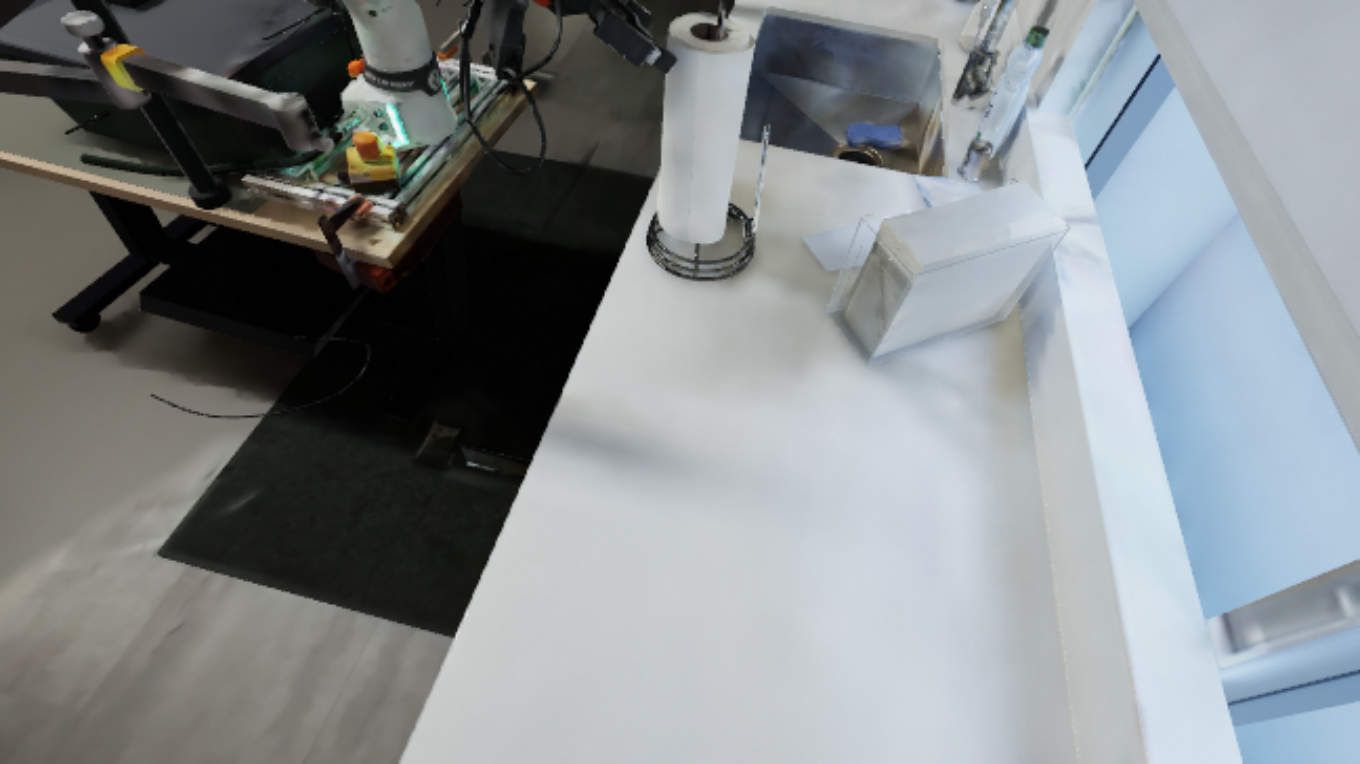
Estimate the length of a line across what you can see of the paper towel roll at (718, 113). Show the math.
Actual size ≈ 25.1 cm
Edge pixels: (710, 12), (726, 211)
Apparent size = √((726 - 710)² + (211 - 12)²) = 200 px
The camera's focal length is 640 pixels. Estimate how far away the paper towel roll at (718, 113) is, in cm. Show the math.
Depth = focal length · actual size / apparent size = 640 · 25.1 / 200 = 80.3 cm
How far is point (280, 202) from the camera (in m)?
1.146
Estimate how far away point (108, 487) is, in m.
1.534
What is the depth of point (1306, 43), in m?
0.590
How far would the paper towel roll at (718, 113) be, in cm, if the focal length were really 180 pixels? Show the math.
Depth = focal length · actual size / apparent size = 180 · 25.1 / 200 = 22.6 cm
